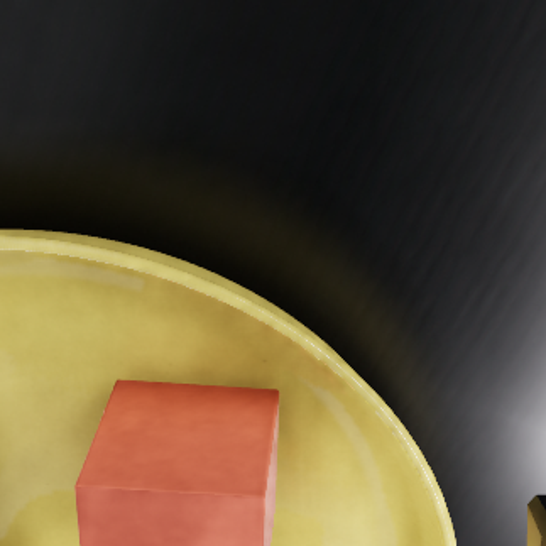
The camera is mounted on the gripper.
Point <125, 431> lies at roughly 20.3 cm from the camera.
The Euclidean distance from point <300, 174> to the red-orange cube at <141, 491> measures 6.8 cm.
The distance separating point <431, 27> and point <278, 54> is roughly 2.9 cm.
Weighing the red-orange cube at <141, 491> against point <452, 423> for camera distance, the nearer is the red-orange cube at <141, 491>.
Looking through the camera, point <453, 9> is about 18.3 cm away.
